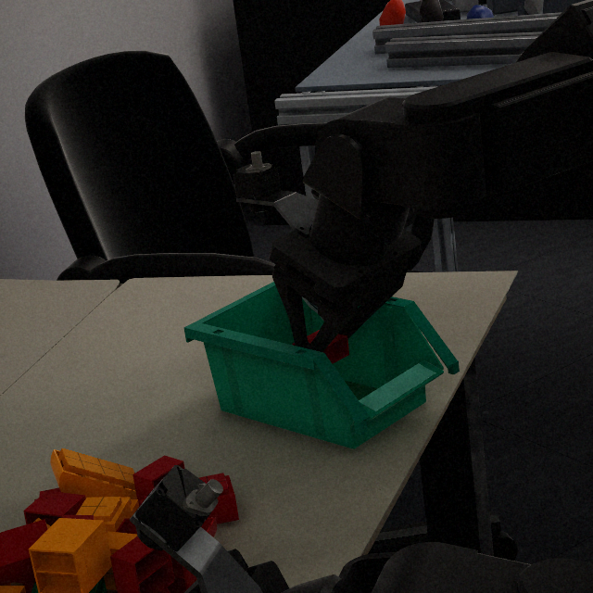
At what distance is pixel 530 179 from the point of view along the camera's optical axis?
40.76 inches

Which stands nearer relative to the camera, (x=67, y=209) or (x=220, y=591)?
(x=220, y=591)

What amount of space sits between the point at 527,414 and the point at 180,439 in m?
1.761

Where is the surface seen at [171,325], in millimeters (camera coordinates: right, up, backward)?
(-114, -27, -1399)

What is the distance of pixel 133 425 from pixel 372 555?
0.547 metres

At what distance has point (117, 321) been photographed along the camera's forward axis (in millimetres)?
1428

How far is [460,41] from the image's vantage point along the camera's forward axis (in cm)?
239.5

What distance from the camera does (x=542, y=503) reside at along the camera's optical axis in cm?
254.8

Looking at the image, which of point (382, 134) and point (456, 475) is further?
point (456, 475)

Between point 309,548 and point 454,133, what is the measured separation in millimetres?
287

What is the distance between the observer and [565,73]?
1042mm

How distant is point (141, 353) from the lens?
1.348 meters

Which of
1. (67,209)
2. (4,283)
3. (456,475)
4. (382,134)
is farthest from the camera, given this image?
(67,209)

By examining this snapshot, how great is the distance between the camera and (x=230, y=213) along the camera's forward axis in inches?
90.88

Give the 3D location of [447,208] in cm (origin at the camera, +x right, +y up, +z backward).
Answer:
(9.9, 5.8, -100.5)

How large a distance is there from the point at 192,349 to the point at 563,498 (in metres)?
1.358

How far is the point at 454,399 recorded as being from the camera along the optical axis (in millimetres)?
1378
